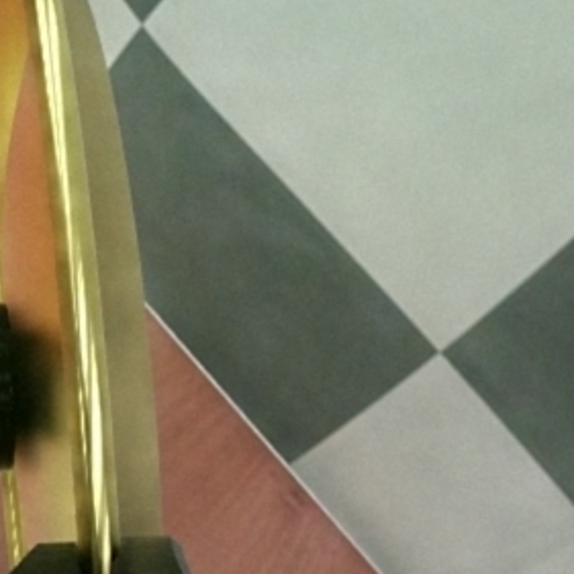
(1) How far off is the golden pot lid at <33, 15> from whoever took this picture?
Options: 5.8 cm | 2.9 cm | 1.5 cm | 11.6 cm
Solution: 11.6 cm
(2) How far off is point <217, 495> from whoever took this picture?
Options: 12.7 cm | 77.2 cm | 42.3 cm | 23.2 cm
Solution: 42.3 cm
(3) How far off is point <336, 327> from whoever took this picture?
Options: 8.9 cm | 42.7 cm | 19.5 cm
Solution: 42.7 cm
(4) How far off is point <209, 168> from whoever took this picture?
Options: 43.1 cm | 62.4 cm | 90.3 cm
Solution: 43.1 cm
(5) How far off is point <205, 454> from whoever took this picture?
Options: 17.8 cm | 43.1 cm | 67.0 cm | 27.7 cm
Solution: 43.1 cm
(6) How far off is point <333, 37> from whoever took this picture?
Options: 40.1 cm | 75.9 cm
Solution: 40.1 cm
